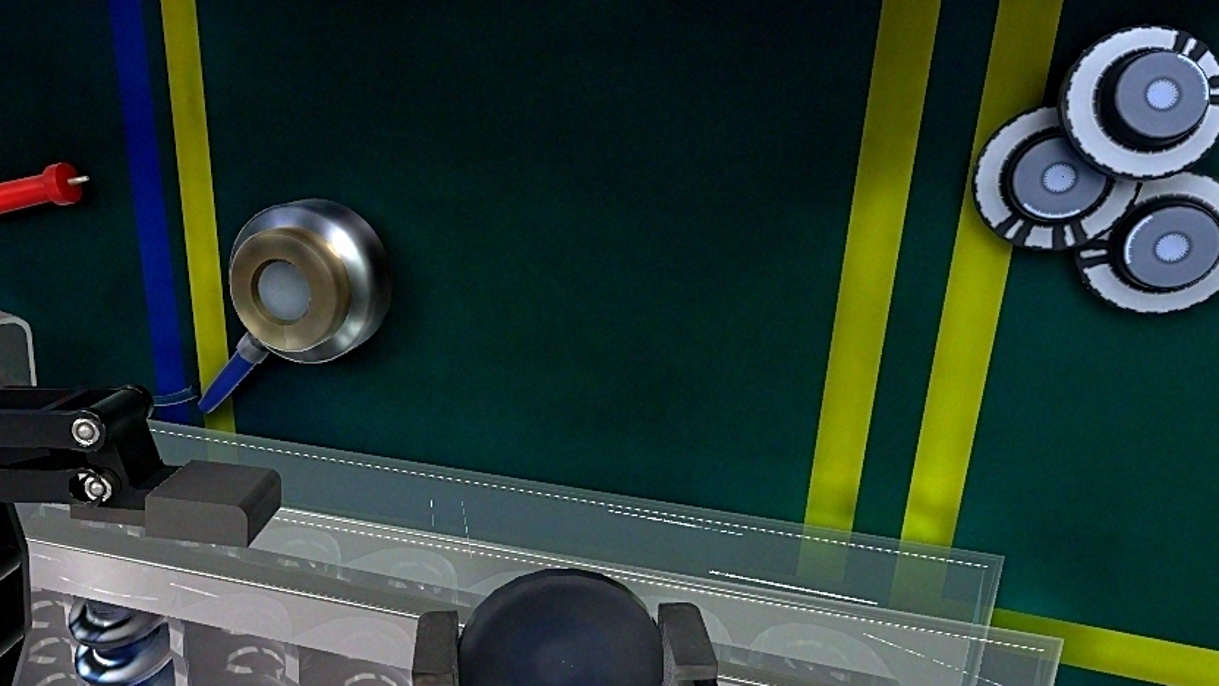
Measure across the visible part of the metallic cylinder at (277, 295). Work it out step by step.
True size ≈ 5.5 cm
Edges: (246, 222), (307, 363)
Apparent size = √((307 - 246)² + (363 - 222)²) = 154 px
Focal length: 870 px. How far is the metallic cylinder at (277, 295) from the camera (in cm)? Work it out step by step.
Distance = focal length × true size / apparent size = 870 × 5.5 / 154 = 31.1 cm
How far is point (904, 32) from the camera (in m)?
0.248
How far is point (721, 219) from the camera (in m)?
0.279
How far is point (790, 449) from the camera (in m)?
0.293
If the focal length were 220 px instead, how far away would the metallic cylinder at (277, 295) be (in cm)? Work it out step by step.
Distance = focal length × true size / apparent size = 220 × 5.5 / 154 = 7.9 cm
